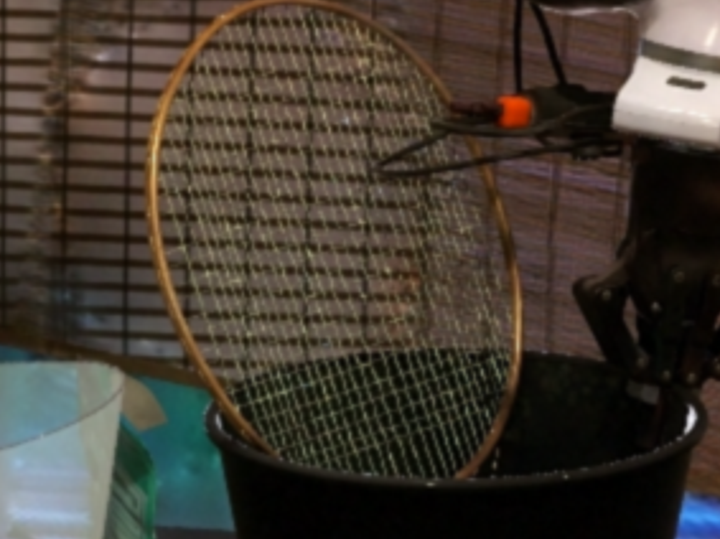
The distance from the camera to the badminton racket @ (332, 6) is 3.28 metres.
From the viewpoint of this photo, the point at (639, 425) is 3.27 metres away.
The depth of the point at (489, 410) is 3.33 metres.
